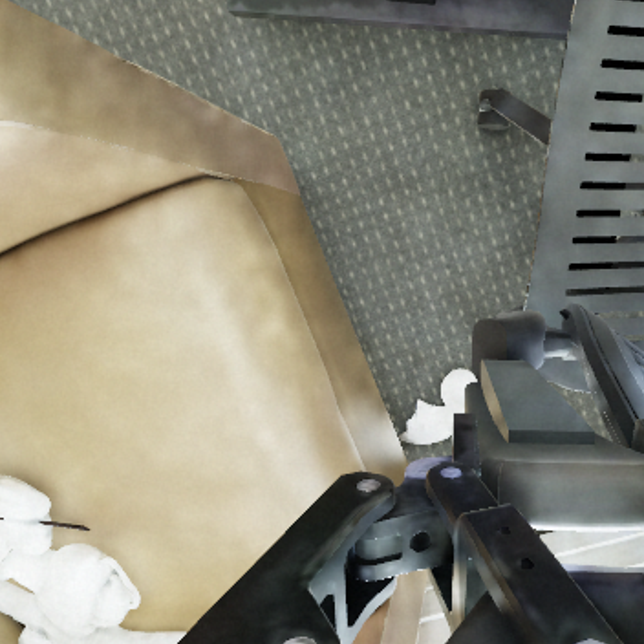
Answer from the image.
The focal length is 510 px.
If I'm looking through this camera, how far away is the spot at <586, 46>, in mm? Depth: 428 mm.
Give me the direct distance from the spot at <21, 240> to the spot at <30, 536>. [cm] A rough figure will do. Straight line: 34 cm.
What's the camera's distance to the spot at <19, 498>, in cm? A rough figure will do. It's 68 cm away.
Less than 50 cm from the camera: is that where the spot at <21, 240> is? Nope.
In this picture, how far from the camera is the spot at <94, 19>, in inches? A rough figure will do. Somewhere near 43 in.
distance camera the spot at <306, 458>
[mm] Around 629 mm.
